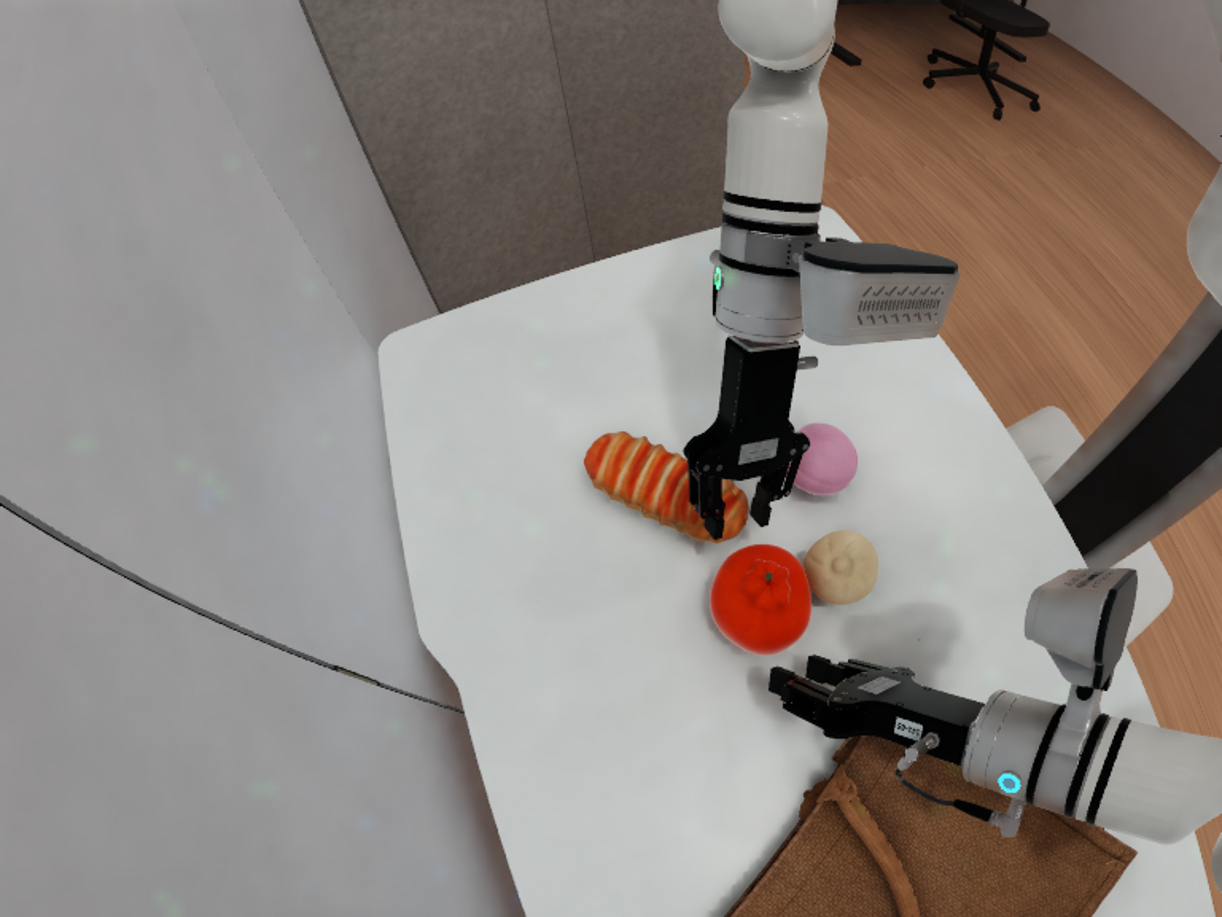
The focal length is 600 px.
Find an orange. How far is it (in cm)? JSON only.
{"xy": [761, 615], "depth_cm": 40.3}
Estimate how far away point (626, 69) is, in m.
0.99
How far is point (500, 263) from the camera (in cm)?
118.0
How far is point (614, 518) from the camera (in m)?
0.52
